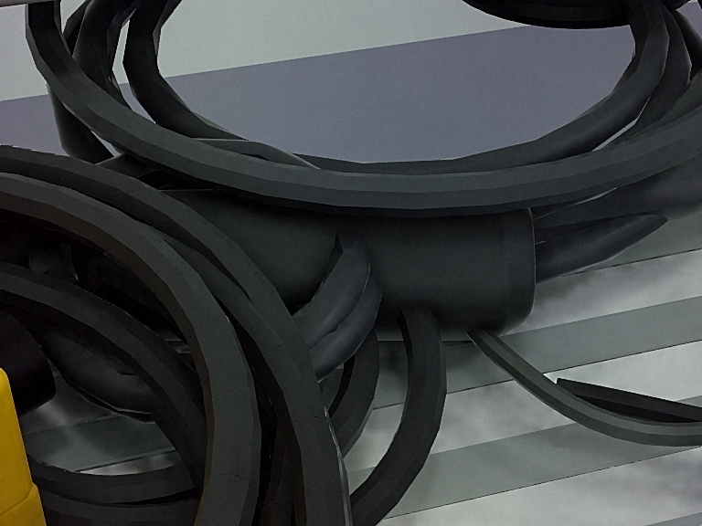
How far does the camera sit from the spot at pixel 195,383?
10.3 in
What's the as-the-crow-flies distance from the spot at pixel 298,485 to the spot at pixel 502,523?
2.8 in
How far back from the lens is the spot at pixel 502,523?
11.2 in
